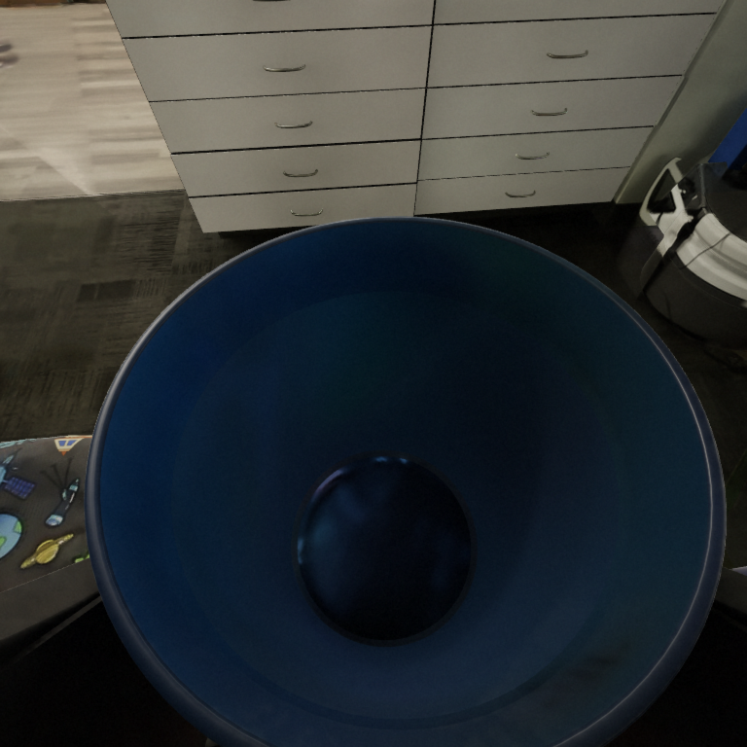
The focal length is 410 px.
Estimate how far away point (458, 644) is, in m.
0.079
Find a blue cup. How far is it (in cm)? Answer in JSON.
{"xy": [293, 480], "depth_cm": 11.4}
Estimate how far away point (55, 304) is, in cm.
143.9
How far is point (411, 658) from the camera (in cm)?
8.2
